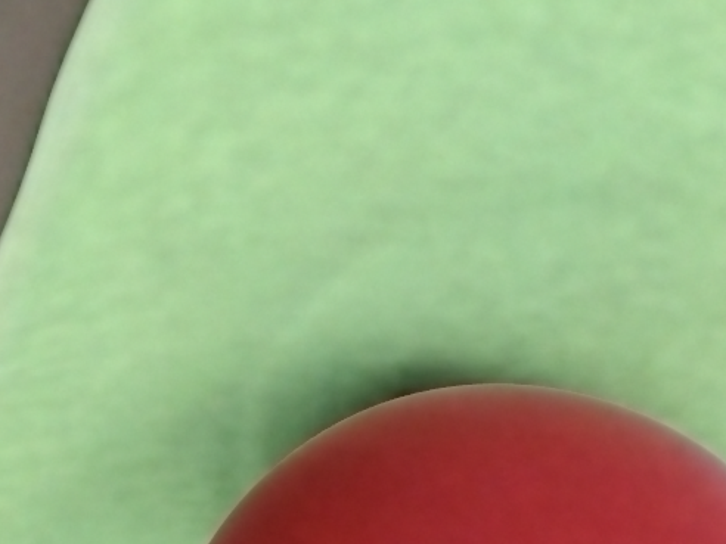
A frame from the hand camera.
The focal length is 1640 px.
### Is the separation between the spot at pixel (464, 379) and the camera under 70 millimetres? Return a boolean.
False

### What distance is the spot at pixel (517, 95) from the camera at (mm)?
112 millimetres

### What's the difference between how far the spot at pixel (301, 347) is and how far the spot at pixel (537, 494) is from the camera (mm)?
24 millimetres

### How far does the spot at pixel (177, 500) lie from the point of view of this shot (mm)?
138 millimetres

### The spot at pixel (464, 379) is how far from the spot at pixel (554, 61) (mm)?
30 millimetres

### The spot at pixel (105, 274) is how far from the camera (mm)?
123 millimetres

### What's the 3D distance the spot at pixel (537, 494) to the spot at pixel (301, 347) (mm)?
30 millimetres

